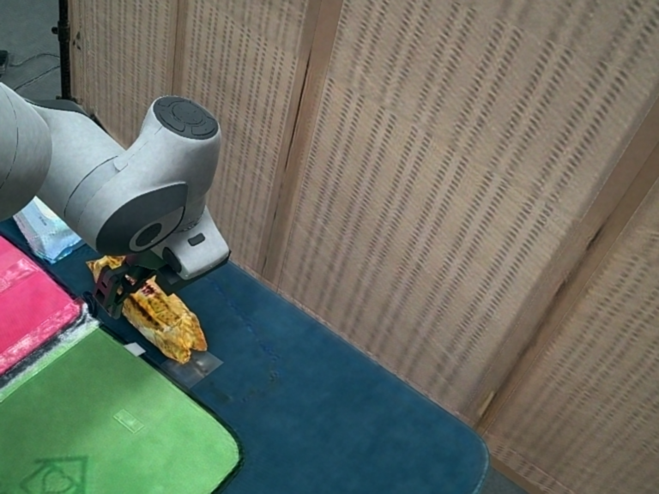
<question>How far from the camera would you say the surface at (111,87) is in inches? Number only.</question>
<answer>85</answer>
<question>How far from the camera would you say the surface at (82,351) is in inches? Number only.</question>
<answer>40</answer>
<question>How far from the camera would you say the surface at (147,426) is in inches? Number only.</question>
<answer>38</answer>
